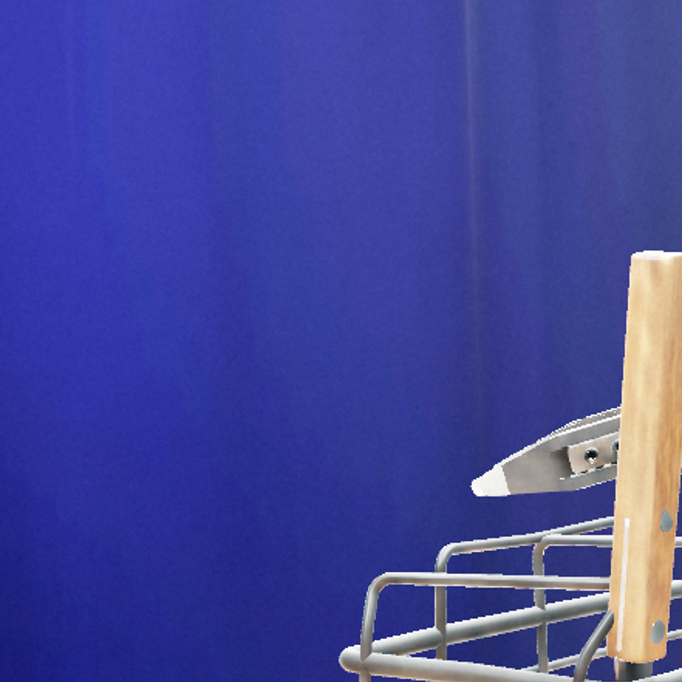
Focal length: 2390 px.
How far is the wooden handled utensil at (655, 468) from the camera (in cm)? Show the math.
Actual size ≈ 1.6 cm
Edges: (617, 465), (680, 470)
Apparent size = √((680 - 617)² + (470 - 465)²) = 63 px
Distance from the camera = focal length × actual size / apparent size = 2390 × 1.6 / 63 = 60.7 cm
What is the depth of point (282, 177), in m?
1.832
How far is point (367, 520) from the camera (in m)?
1.809
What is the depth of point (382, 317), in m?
1.811
